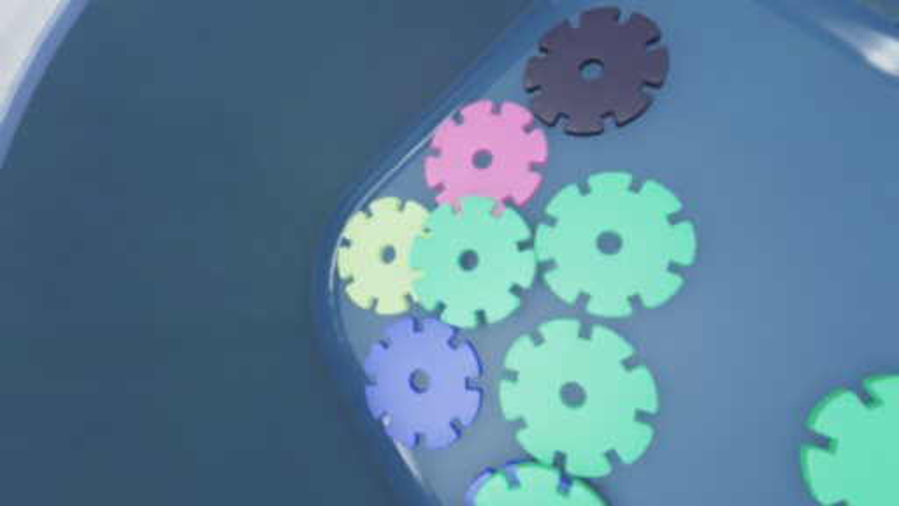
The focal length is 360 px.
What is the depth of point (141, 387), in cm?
6.5
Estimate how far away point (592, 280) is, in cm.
8.1
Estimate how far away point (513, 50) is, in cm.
9.8
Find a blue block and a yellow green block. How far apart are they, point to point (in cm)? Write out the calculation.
Blue block: pixel (406, 354), depth ≈ 9.4 cm
Yellow green block: pixel (357, 264), depth ≈ 10.3 cm
Gap in the image plane ≈ 2.8 cm
Depth gap = 10.3 − 9.4 = 0.9 cm
Total distance = √(gap in the image plane² + depth gap²) = √(2.8² + 0.9²) = 2.9 cm
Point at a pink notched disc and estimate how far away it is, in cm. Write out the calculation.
Location: (499, 185)
Edge pixels: (440, 154), (545, 163)
Apparent size = √((545 − 440)² + (163 − 154)²) = 105 px
True size ≈ 2.8 cm
Depth = focal length × true size / apparent size = 360 × 2.8 / 105 = 9.6 cm
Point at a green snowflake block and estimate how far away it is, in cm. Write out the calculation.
Location: (652, 224)
Edge pixels: (588, 179), (636, 295)
Apparent size = √((636 − 588)² + (295 − 179)²) = 126 px
True size ≈ 2.8 cm
Depth = focal length × true size / apparent size = 360 × 2.8 / 126 = 8.0 cm
